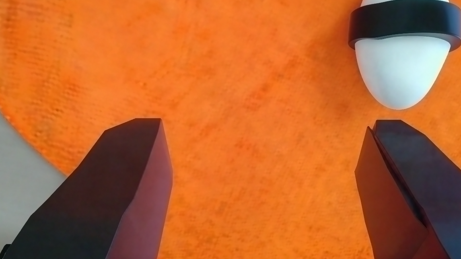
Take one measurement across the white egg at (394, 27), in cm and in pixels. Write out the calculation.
True size ≈ 3.7 cm
Edge pixels: (361, 3), (444, 62)
Apparent size = √((444 - 361)² + (62 - 3)²) = 102 px
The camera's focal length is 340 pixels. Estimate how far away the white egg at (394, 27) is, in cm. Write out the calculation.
Distance = focal length × true size / apparent size = 340 × 3.7 / 102 = 12.3 cm
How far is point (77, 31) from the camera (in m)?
0.13
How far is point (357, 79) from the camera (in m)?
0.15
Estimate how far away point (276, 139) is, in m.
0.15
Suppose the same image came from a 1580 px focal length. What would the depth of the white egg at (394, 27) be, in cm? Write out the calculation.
Distance = focal length × true size / apparent size = 1580 × 3.7 / 102 = 57.3 cm
